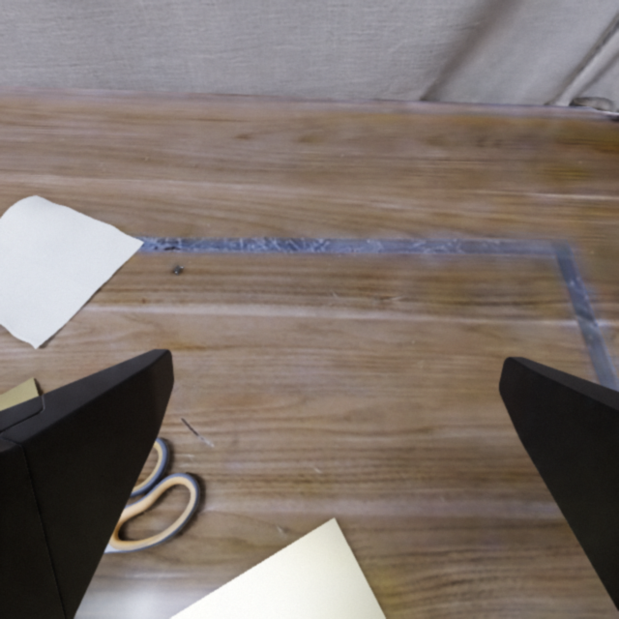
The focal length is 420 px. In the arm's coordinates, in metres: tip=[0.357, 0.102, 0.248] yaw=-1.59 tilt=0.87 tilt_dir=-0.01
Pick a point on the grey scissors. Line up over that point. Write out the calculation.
Grey scissors: at (125, 545)
Spot straight below the gripper: (309, 489)
Gap right in the picture ~ -0.133 m
Gap up in the picture ~ -0.042 m
Picture right, in the arm's axes = (cos(yaw), sin(yaw)) = (cos(-1.59), sin(-1.59)) = (-0.019, -1.000)
Picture up, in the arm's axes = (-sin(yaw), cos(yaw)) = (1.000, -0.019)
Move = gap right * picture right + gap up * picture up = -0.133 * (-0.019, -1.000) + (-0.042) * (1.000, -0.019) = (-0.039, 0.134) m
Goal = tip + move = (0.357, 0.102) + (-0.039, 0.134) = (0.318, 0.236) m
Length of the move = sqrt((-0.039)**2 + 0.134**2) = 0.140 m
Lined up before the move (within 0.02 m)? 0.140 >= 0.02, so no
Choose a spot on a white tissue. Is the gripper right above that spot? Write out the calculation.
White tissue: at (43, 256)
Spot straight below the gripper: (309, 489)
Gap right in the picture ~ -0.280 m
Gap up in the picture ~ 0.220 m
Picture right, in the arm's axes = (cos(yaw), sin(yaw)) = (cos(-1.59), sin(-1.59)) = (-0.019, -1.000)
Picture up, in the arm's axes = (-sin(yaw), cos(yaw)) = (1.000, -0.019)
Move = gap right * picture right + gap up * picture up = -0.280 * (-0.019, -1.000) + 0.220 * (1.000, -0.019) = (0.225, 0.276) m
Goal = tip + move = (0.357, 0.102) + (0.225, 0.276) = (0.582, 0.378) m
Length of the move = sqrt(0.225**2 + 0.276**2) = 0.356 m
Lined up (within 0.02 m)? 0.356 >= 0.02, so no
